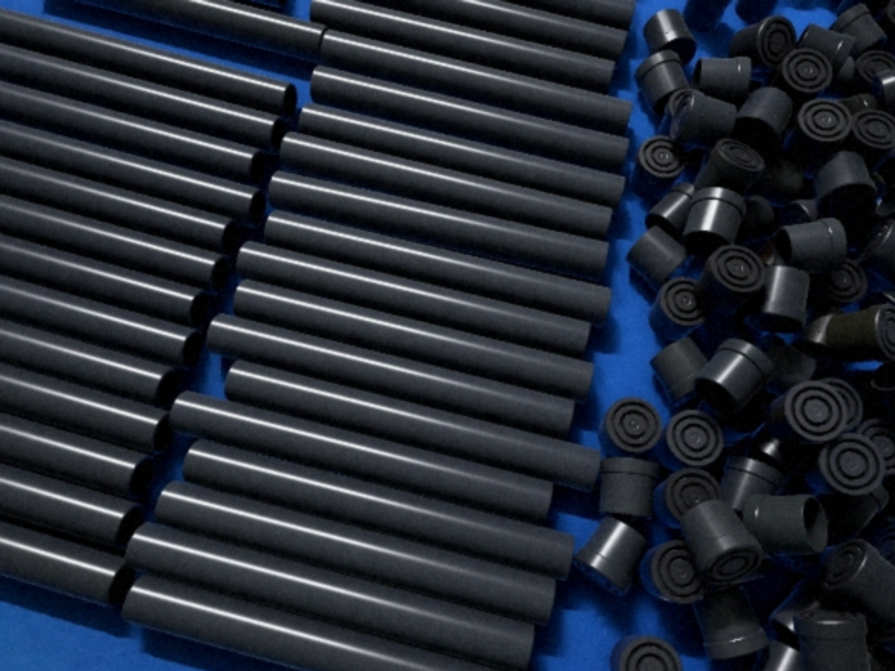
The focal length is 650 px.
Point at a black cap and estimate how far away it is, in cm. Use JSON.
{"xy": [670, 158], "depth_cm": 42.5}
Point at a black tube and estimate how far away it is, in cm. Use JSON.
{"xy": [36, 260], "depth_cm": 39.1}
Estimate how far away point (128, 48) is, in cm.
44.1
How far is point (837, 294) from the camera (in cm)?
39.9
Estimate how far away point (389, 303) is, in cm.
39.5
